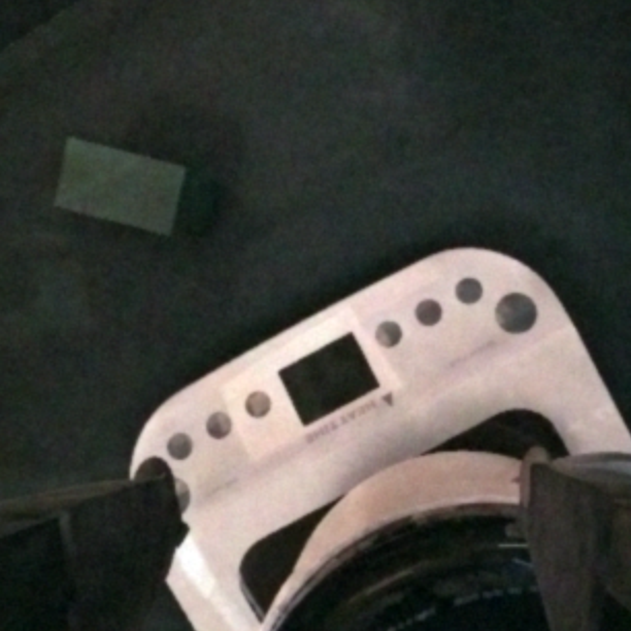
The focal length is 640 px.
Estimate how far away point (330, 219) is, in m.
0.230
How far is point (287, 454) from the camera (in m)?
0.205
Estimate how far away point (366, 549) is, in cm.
14.0
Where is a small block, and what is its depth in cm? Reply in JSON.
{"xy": [157, 192], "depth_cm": 19.2}
